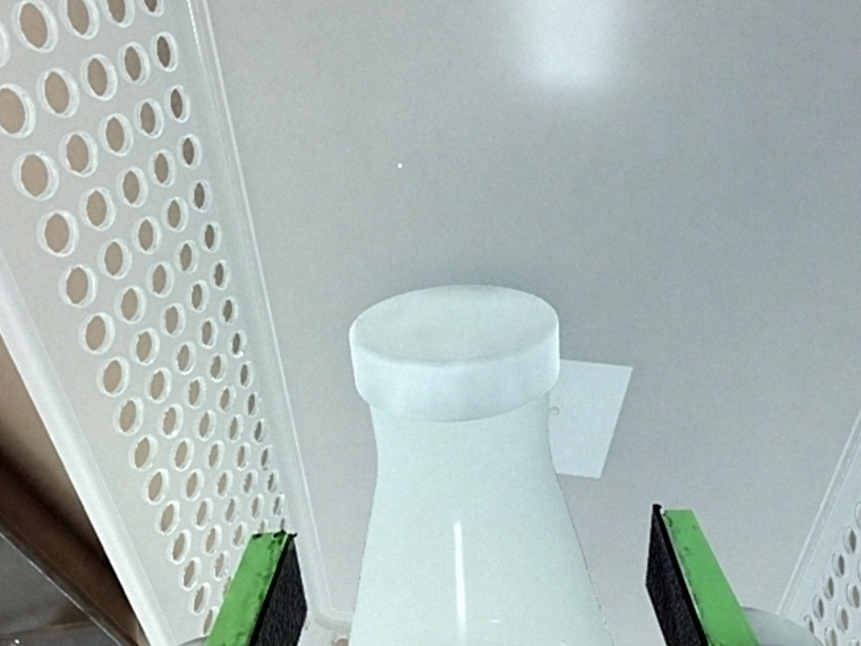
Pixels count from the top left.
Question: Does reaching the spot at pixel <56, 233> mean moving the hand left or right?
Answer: Going by the photo, left.

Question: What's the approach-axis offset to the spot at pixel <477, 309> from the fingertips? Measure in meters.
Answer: 0.038 meters from the fingertips.

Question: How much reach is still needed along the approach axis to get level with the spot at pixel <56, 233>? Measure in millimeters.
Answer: 81 millimeters or so.

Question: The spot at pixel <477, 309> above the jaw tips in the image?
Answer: Yes.

